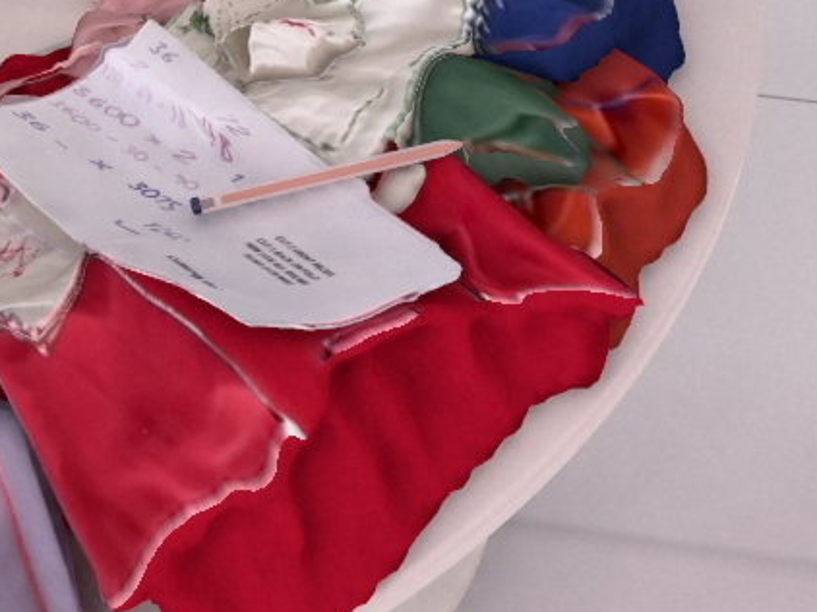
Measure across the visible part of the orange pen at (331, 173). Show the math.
Actual span: about 12.3 cm
Edges: (191, 207), (464, 142)
Apparent span = sqrt((464 - 191)^2 + (207 - 142)^2) = 281 px
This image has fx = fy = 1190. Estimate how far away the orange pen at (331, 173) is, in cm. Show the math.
Depth = focal length * actual span / apparent span = 1190 * 12.3 / 281 = 52.1 cm
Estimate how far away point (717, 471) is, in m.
1.25
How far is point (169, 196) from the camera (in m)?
0.53
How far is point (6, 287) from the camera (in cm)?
49.2
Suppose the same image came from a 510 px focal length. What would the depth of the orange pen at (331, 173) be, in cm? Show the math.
Depth = focal length * actual span / apparent span = 510 * 12.3 / 281 = 22.3 cm
